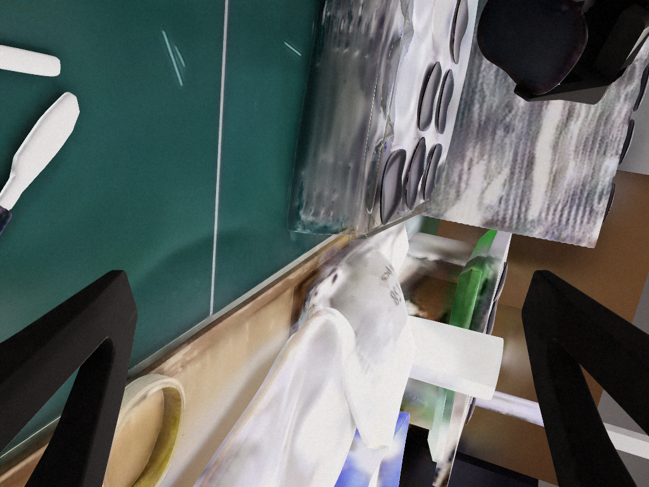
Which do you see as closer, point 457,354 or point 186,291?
point 186,291

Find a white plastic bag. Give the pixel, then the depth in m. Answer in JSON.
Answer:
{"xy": [370, 340], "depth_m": 0.621}

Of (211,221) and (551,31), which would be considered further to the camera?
(211,221)

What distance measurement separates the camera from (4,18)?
23.1 cm

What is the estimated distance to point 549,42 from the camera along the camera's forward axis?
0.371 metres

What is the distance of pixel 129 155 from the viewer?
12.61 inches

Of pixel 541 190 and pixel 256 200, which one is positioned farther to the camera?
pixel 541 190

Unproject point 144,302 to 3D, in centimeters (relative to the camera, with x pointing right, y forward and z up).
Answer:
(-11.9, 36.5, -3.9)

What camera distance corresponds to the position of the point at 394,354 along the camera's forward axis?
65.0cm

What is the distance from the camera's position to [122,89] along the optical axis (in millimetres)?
303

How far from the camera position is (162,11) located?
0.319 meters

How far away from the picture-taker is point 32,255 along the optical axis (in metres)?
0.272

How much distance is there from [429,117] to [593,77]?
9.81 inches

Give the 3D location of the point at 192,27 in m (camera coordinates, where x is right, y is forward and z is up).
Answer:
(-0.083, 0.348, 0.136)

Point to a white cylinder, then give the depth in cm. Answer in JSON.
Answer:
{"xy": [463, 373], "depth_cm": 86.1}

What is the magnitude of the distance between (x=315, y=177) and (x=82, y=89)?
0.915 feet

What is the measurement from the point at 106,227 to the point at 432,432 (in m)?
0.892

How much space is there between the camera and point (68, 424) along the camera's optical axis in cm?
10.6

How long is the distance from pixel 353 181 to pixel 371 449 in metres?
0.467
